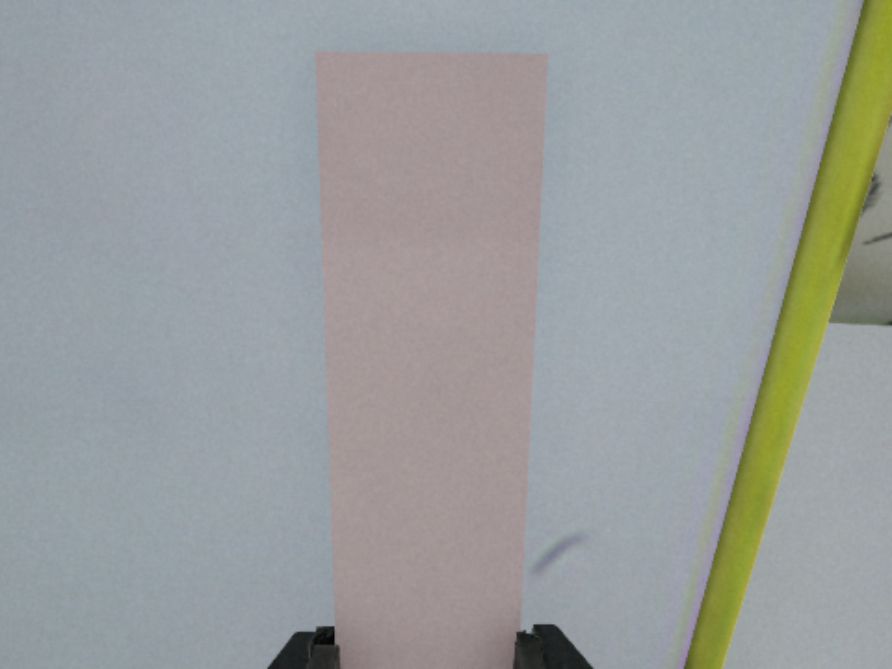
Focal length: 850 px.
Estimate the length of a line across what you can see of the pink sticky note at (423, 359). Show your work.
True size ≈ 2.0 cm
Opposite edges: (325, 359), (533, 359)
Size in the image = 533 - 325 = 208 px
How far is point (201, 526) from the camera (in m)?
0.141
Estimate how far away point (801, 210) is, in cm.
11.5
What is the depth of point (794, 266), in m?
0.119
